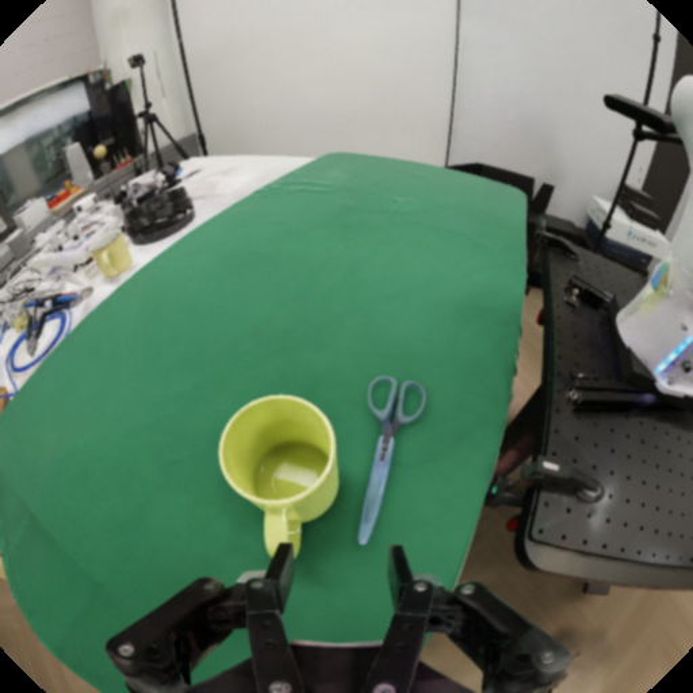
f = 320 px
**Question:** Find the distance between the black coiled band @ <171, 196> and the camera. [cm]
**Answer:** Around 64.1 cm.

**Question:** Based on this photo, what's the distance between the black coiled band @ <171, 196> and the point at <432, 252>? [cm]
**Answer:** Around 63.2 cm.

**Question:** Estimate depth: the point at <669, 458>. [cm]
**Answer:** Around 24.9 cm.

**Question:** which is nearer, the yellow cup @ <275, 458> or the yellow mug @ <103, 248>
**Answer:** The yellow cup.

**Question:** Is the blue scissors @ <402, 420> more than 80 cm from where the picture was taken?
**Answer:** No.

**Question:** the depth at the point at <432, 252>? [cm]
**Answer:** Around 53.8 cm.

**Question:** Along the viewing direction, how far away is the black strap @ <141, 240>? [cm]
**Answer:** Around 65.5 cm.

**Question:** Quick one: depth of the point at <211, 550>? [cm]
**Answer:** Around 22.8 cm.

